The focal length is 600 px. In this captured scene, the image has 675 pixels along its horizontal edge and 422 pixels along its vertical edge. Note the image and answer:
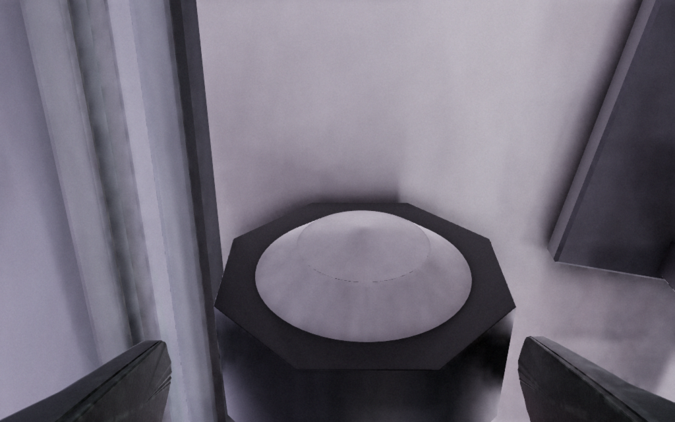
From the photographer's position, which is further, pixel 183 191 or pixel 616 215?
pixel 183 191

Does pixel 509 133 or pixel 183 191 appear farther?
pixel 183 191

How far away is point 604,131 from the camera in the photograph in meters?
0.152

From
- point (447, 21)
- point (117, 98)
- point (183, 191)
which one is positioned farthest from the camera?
point (117, 98)

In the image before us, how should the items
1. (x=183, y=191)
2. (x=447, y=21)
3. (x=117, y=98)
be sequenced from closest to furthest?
(x=447, y=21) → (x=183, y=191) → (x=117, y=98)

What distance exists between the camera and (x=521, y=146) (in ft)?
0.531

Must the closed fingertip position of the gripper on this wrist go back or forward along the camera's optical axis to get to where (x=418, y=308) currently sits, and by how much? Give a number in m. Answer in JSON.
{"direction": "back", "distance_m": 0.018}

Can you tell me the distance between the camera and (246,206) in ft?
0.559

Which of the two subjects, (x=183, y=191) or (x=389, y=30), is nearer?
(x=389, y=30)

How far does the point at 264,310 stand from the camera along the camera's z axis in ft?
0.414

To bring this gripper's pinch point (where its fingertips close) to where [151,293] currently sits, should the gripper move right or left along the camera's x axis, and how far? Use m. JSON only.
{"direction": "left", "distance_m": 0.070}

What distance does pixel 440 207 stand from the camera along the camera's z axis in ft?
0.558

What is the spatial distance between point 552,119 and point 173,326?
0.155 metres

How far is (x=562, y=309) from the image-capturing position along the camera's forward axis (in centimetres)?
18.5

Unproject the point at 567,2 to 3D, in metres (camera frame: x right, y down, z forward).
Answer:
(0.055, -0.050, 0.146)

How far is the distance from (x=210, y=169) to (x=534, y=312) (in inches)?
4.30

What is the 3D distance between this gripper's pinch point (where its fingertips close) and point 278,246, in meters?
0.025

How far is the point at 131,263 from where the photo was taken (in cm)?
23.3

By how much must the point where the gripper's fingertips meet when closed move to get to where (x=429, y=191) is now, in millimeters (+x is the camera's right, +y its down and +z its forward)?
(25, -34, 28)

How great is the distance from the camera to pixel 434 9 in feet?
0.481

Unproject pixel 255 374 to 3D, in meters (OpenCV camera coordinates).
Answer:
(-0.017, 0.034, 0.125)

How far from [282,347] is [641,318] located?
0.126 metres

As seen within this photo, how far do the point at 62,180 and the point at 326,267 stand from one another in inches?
4.78

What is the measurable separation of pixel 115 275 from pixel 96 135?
52mm

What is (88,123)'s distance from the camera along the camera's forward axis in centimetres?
19.6

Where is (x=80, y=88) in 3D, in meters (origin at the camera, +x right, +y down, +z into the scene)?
(-0.081, -0.039, 0.191)

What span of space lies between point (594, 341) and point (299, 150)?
111 millimetres
